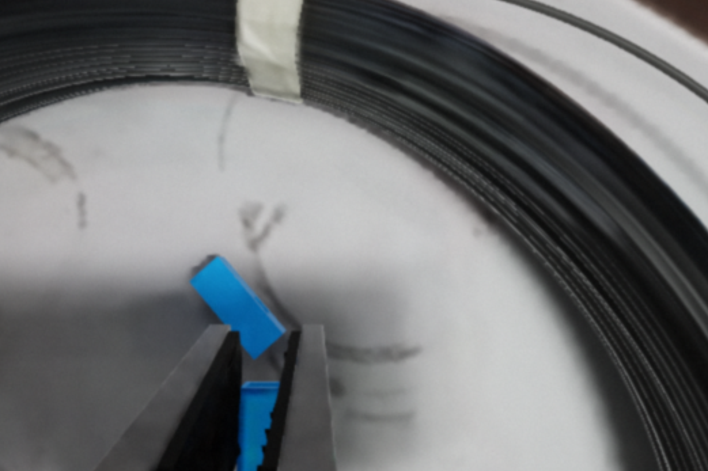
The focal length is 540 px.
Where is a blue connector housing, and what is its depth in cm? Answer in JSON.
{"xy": [227, 300], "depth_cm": 13.8}
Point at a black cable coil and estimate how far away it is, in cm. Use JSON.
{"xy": [604, 209], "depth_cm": 10.8}
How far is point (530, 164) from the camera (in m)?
0.112
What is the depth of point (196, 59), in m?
0.133
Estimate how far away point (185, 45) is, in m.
0.126
